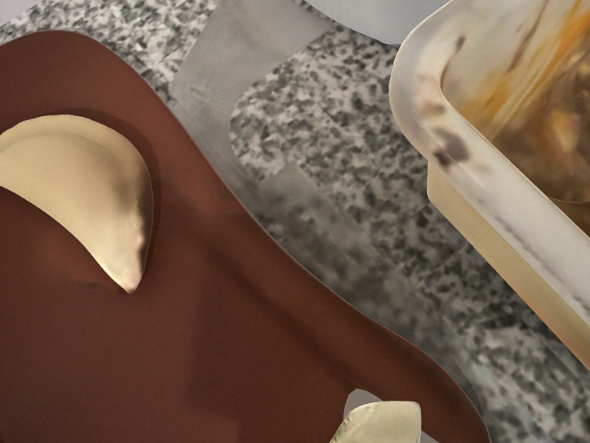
> Which one is farther, camera-wise: the empanada at (73, 172) or pixel (92, 107)?
Pixel (92, 107).
> Estimate depth: pixel (551, 55).
Approx. 21.5 cm.
> If you stretched a string from the empanada at (73, 172) straight to pixel (551, 55), how long would it be?
Approx. 19.7 cm.
> From this vantage point, how far off is pixel (97, 220)?
Approx. 21.9 cm.
